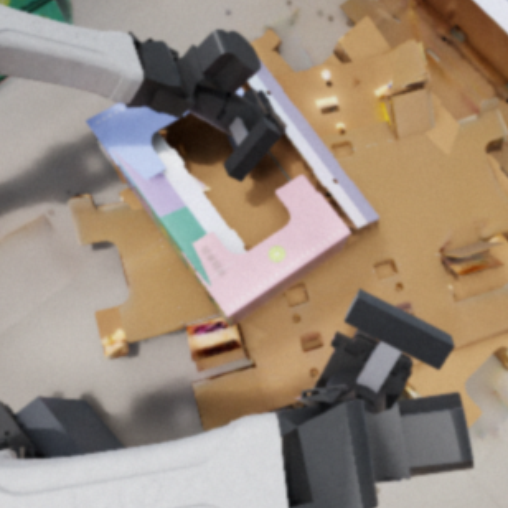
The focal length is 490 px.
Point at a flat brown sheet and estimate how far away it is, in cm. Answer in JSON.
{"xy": [352, 104], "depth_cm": 97.4}
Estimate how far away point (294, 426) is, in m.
0.292
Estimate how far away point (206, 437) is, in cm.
27.9
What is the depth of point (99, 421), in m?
0.824
